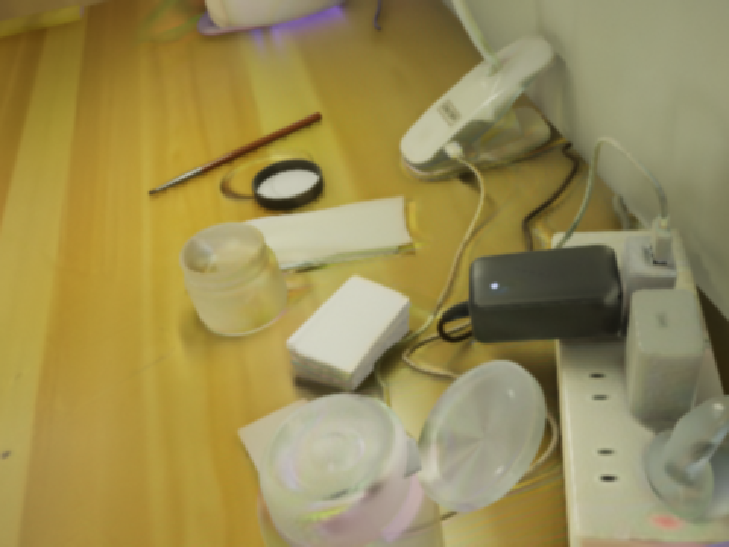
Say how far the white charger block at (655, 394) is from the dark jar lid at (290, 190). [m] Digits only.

0.312

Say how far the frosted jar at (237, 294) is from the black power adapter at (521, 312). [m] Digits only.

0.162

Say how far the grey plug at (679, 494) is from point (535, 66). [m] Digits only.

0.310

